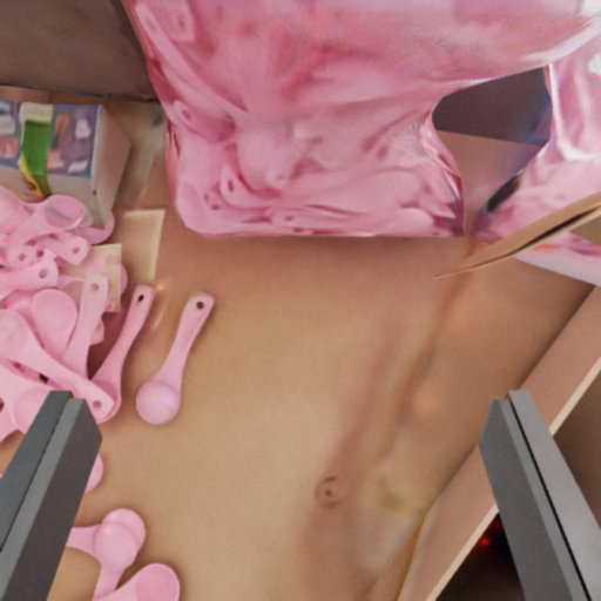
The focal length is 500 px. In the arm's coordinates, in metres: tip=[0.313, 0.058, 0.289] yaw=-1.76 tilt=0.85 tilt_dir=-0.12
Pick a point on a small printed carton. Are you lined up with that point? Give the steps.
Small printed carton: pixel (78, 176)
Spot straight below the gripper: (328, 380)
Gap right in the image ≈ -0.186 m
Gap up in the image ≈ 0.153 m
Image right, in the arm's axes = (cos(yaw), sin(yaw)) = (cos(-1.76), sin(-1.76)) = (-0.188, -0.982)
Image up, in the arm's axes = (-sin(yaw), cos(yaw)) = (0.982, -0.188)
Move = gap right · image right + gap up · image up = -0.186 · (-0.188, -0.982) + 0.153 · (0.982, -0.188) = (0.185, 0.154) m
New position = tip + move = (0.313, 0.058) + (0.185, 0.154) = (0.498, 0.212) m
Length of the move = √(0.185² + 0.154²) = 0.241 m
Lined up (within 0.02 m)? 0.241 ≥ 0.02, so no
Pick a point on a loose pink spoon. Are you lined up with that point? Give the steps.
Loose pink spoon: pixel (89, 321)
Spot straight below the gripper: (328, 380)
Gap right in the image ≈ -0.181 m
Gap up in the image ≈ 0.046 m
Image right, in the arm's axes = (cos(yaw), sin(yaw)) = (cos(-1.76), sin(-1.76)) = (-0.188, -0.982)
Image up, in the arm's axes = (-sin(yaw), cos(yaw)) = (0.982, -0.188)
Move = gap right · image right + gap up · image up = -0.181 · (-0.188, -0.982) + 0.046 · (0.982, -0.188) = (0.079, 0.169) m
New position = tip + move = (0.313, 0.058) + (0.079, 0.169) = (0.392, 0.227) m
Length of the move = √(0.079² + 0.169²) = 0.187 m
Lined up (within 0.02 m)? 0.187 ≥ 0.02, so no
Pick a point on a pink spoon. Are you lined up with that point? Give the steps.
Pink spoon: pixel (60, 325)
Spot straight below the gripper: (328, 380)
Gap right in the image ≈ -0.209 m
Gap up in the image ≈ 0.043 m
Image right, in the arm's axes = (cos(yaw), sin(yaw)) = (cos(-1.76), sin(-1.76)) = (-0.188, -0.982)
Image up, in the arm's axes = (-sin(yaw), cos(yaw)) = (0.982, -0.188)
Move = gap right · image right + gap up · image up = -0.209 · (-0.188, -0.982) + 0.043 · (0.982, -0.188) = (0.082, 0.197) m
New position = tip + move = (0.313, 0.058) + (0.082, 0.197) = (0.395, 0.255) m
Length of the move = √(0.082² + 0.197²) = 0.213 m
Lined up (within 0.02 m)? 0.213 ≥ 0.02, so no
